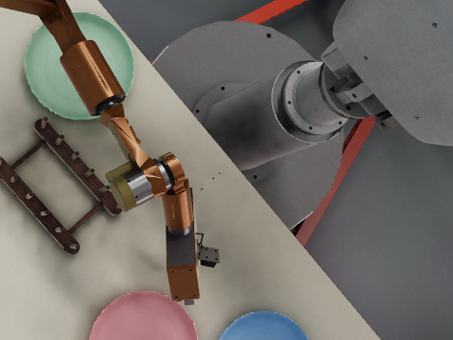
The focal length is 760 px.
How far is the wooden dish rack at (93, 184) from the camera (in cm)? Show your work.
Actual size: about 12.3 cm
Opposite edges: (29, 210), (82, 162)
Size in the image = sqrt((82 - 29)^2 + (210 - 162)^2) = 72 px
Depth = focal length * actual size / size in the image = 760 * 12.3 / 72 = 129.8 cm
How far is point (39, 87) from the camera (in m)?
1.316
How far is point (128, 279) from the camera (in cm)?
131.9
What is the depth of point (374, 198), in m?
2.275
